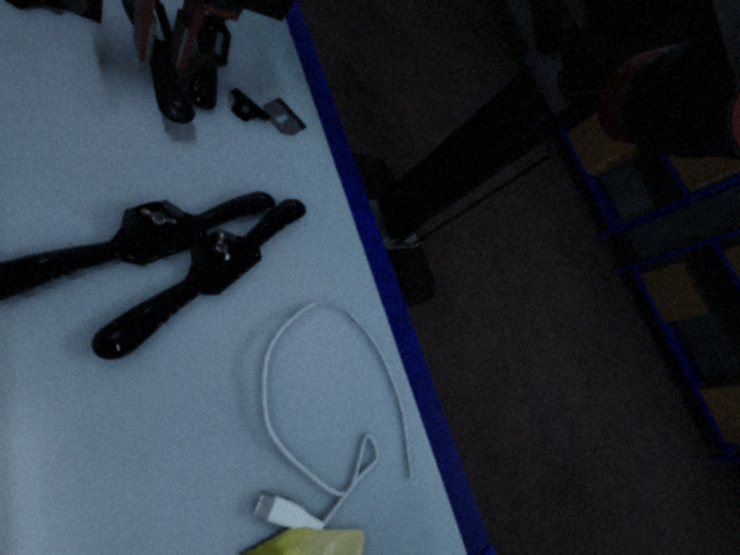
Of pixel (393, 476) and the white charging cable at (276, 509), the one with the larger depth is pixel (393, 476).
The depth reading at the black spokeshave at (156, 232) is 25 cm.
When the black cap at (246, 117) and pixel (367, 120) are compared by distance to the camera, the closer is the black cap at (246, 117).
